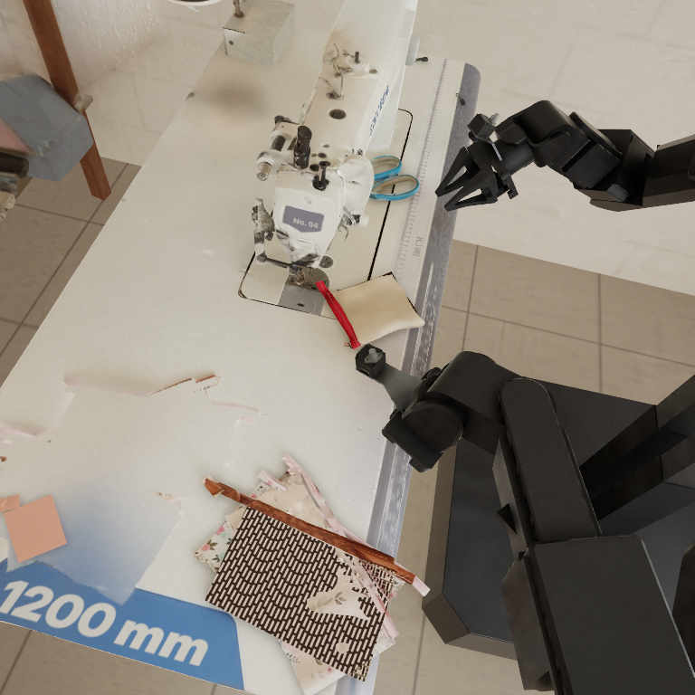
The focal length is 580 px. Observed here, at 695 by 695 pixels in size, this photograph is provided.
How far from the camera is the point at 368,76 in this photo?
801mm

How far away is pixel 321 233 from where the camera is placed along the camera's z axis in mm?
715

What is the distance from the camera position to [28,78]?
1.65m

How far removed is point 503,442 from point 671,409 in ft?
2.05

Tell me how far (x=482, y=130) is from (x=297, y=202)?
296 millimetres

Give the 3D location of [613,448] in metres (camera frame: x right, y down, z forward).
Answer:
(0.520, 0.197, 1.129)

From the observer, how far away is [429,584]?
4.231 ft

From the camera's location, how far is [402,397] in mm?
625

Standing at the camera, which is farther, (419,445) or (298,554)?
(298,554)

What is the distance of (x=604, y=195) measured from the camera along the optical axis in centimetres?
100.7

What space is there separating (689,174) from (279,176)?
0.55m

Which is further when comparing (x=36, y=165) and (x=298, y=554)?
(x=36, y=165)

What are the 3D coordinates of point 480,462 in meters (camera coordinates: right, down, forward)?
(0.299, 0.260, 1.300)

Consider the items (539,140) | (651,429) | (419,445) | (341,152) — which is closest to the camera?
(419,445)

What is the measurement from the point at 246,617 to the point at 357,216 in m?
0.51

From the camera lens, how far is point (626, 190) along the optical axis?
99.6cm

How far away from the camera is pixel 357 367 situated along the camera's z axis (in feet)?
2.09
